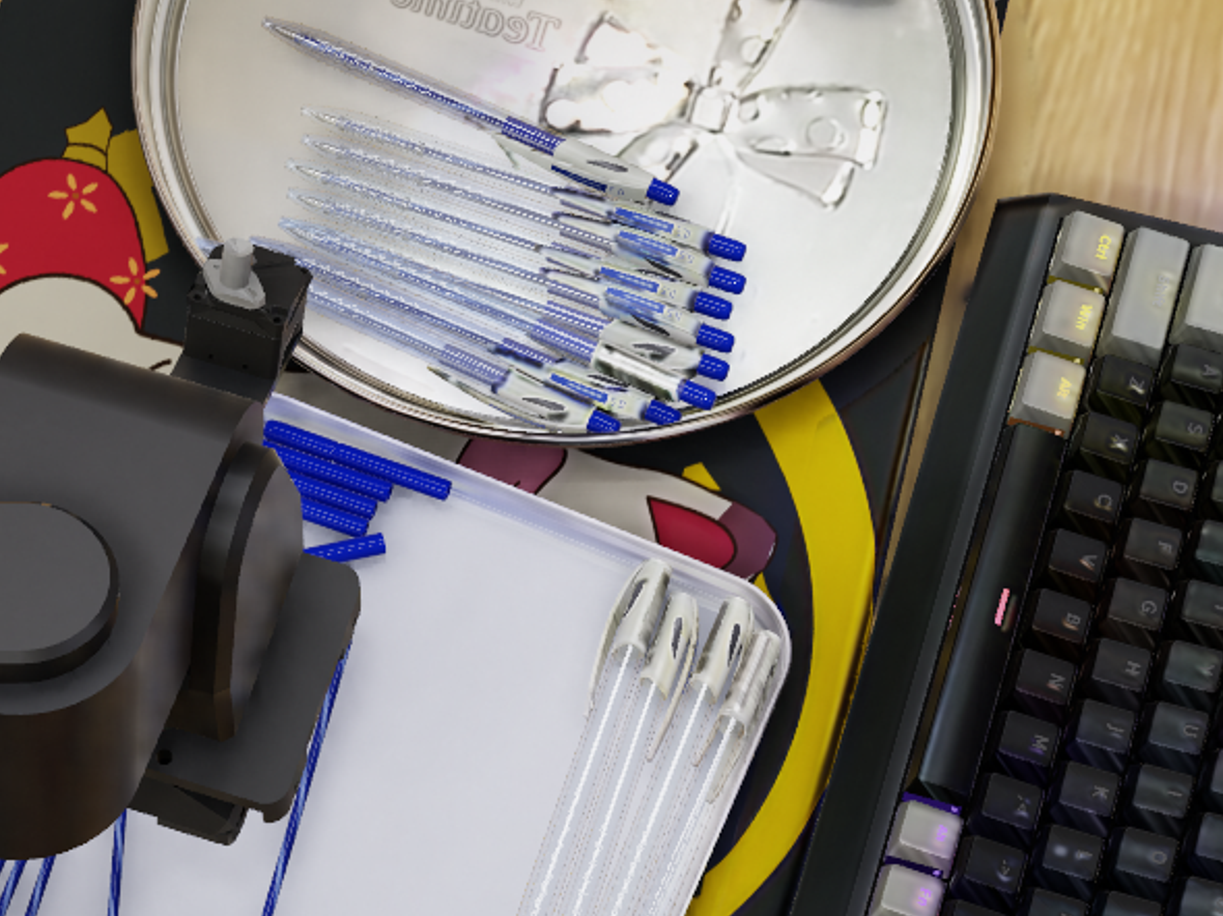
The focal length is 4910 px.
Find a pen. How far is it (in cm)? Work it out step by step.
Location: (618, 401)
Endpoints: (251, 234), (646, 411)
Apparent span = √((646 − 251)² + (411 − 234)²) = 433 px
Actual span ≈ 12.8 cm
Distance = focal length × actual span / apparent span = 4910 × 12.8 / 433 = 145.1 cm
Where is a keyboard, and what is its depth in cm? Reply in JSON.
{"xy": [1132, 745], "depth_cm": 133.2}
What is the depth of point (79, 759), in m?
1.07
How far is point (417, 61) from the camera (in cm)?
147.2
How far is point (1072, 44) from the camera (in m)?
1.47
